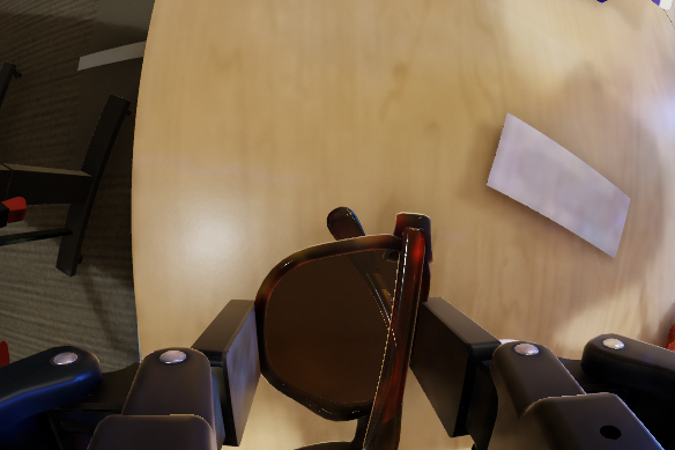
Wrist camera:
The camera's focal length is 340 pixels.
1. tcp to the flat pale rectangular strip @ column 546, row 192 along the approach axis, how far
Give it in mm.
34 millimeters
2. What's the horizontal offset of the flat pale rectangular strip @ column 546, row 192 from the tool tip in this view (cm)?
9.8 centimeters to the right
